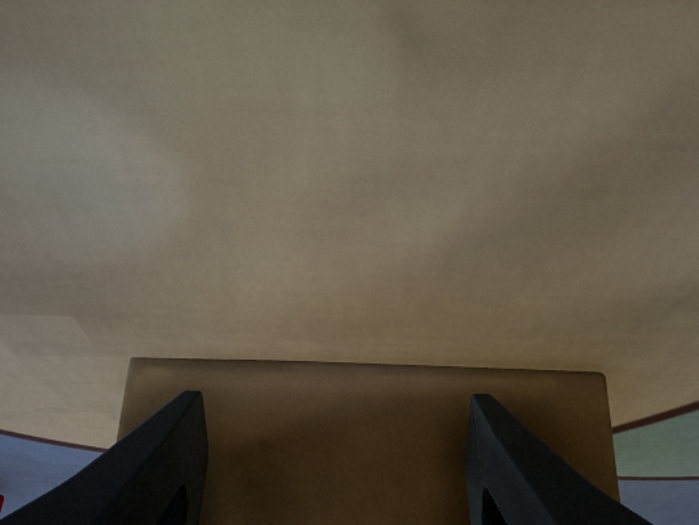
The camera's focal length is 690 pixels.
Given the spot at (57, 313) and the spot at (163, 110), the farther one from the lens is the spot at (57, 313).
The spot at (521, 154) and the spot at (492, 315) differ in depth, and the closer of them is the spot at (521, 154).
The camera sees the spot at (689, 487) at a depth of 8 inches.
